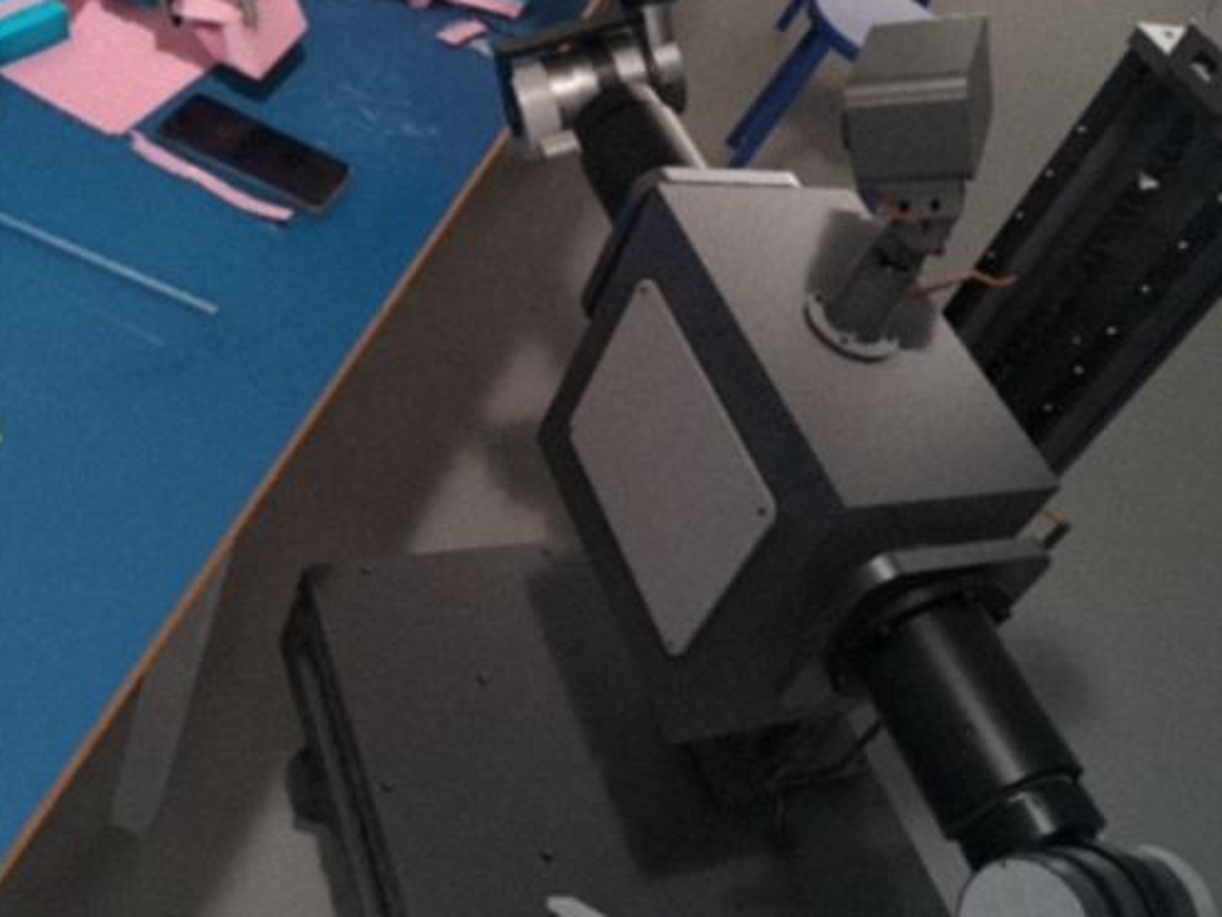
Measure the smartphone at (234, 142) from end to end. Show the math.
True span ≈ 16.3 cm
Endpoints: (172, 112), (338, 193)
Span in pixels = √((338 - 172)² + (193 - 112)²) = 185 px
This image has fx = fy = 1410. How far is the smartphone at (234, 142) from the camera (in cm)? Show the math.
Depth = focal length · true span / span in pixels = 1410 · 16.3 / 185 = 124.2 cm
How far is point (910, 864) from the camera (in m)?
1.410
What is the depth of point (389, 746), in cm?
130.8
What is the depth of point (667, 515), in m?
1.014
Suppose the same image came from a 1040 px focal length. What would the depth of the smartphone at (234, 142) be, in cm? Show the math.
Depth = focal length · true span / span in pixels = 1040 · 16.3 / 185 = 91.6 cm
